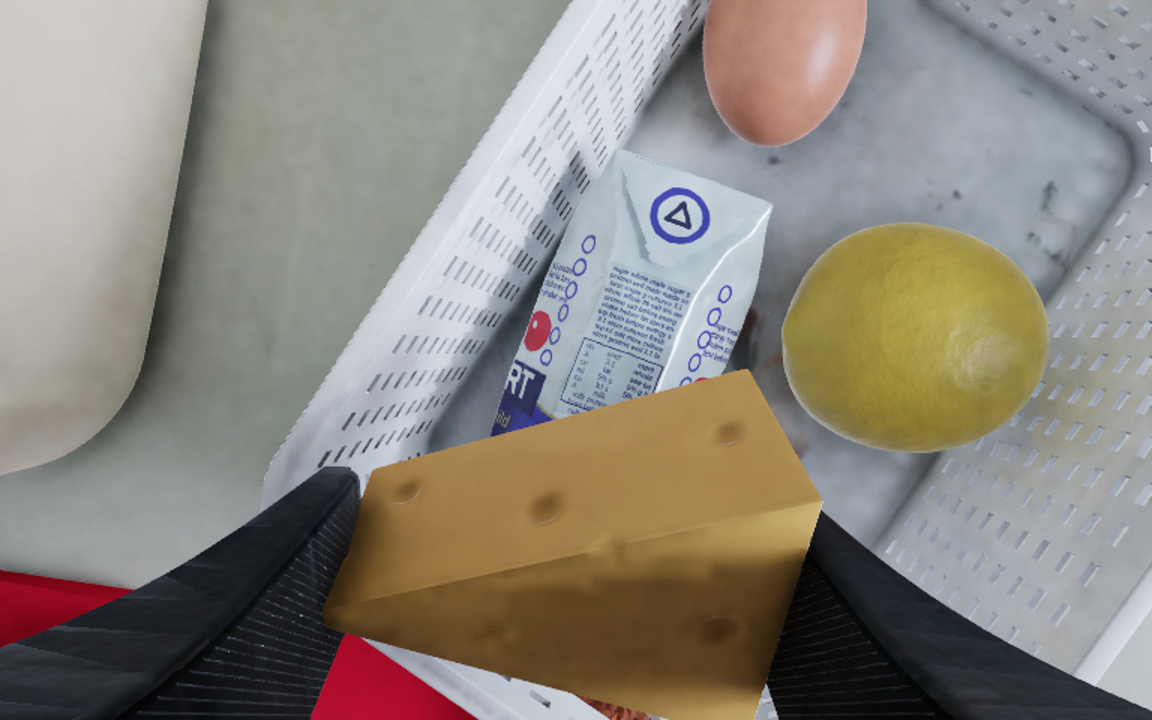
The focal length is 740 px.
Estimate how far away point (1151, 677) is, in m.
0.220
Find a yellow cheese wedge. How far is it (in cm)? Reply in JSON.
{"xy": [609, 509], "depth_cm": 10.5}
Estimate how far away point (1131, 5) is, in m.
0.175
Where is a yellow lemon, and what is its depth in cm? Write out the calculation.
Position in the image: (876, 360)
Endpoints: (879, 449), (952, 229)
Size in pixels = √((952 - 879)² + (449 - 229)²) = 232 px
Actual size ≈ 5.5 cm
Depth = focal length × actual size / size in pixels = 740 × 5.5 / 232 = 17.5 cm
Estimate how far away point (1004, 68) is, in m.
0.216
